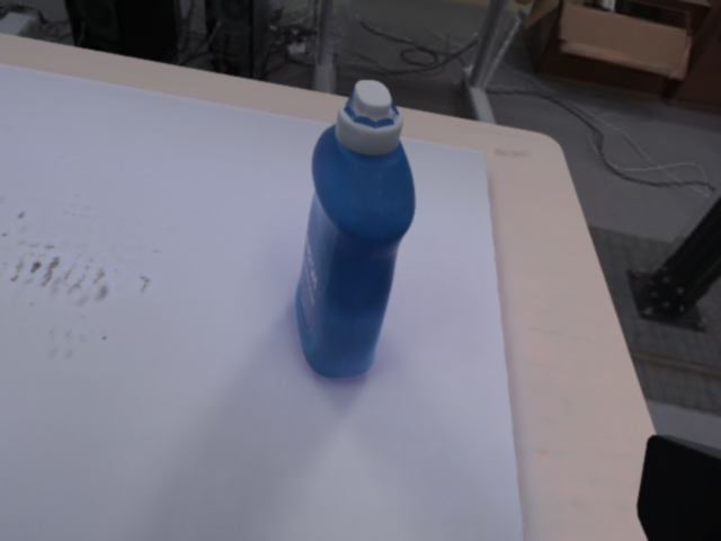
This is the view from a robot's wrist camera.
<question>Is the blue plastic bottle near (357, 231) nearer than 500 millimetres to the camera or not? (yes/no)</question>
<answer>Yes.</answer>
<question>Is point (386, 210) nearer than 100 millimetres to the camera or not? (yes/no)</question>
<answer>No.</answer>
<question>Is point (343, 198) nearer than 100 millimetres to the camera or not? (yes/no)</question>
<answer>No.</answer>
